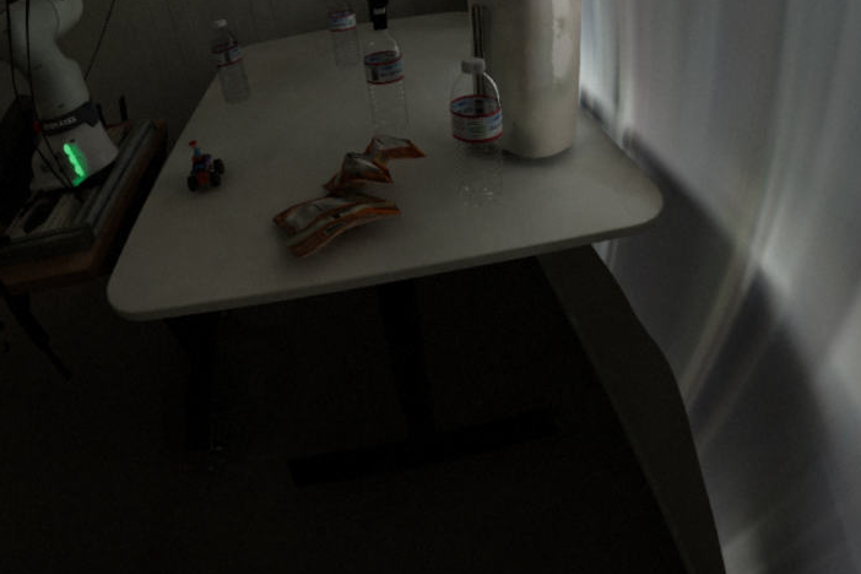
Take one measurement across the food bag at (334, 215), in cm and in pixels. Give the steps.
True span ≈ 13.0 cm
Opposite edges: (288, 236), (375, 197)
Span in pixels = √((375 − 288)² + (236 − 197)²) = 95 px
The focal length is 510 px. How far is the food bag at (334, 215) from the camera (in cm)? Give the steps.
Distance from the camera = focal length × true span ÷ span in pixels = 510 × 13.0 ÷ 95 = 69.8 cm
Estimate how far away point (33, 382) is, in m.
1.396
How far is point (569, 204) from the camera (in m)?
0.662
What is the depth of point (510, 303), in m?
1.535
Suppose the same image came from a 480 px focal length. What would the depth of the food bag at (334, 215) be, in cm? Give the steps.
Distance from the camera = focal length × true span ÷ span in pixels = 480 × 13.0 ÷ 95 = 65.7 cm
